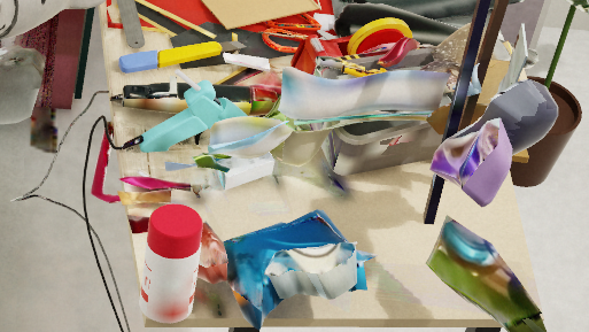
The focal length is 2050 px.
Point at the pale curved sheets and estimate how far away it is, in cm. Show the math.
Position in the image: (400, 89)
Edge pixels: (281, 92), (441, 96)
Size in pixels = sqrt((441 - 281)**2 + (96 - 92)**2) = 160 px
Actual size ~ 23.4 cm
Depth = focal length * actual size / size in pixels = 2050 * 23.4 / 160 = 299.8 cm
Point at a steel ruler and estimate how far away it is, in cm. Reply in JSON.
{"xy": [132, 15], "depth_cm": 319.1}
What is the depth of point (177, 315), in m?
2.741
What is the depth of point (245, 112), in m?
3.041
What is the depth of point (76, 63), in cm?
400.1
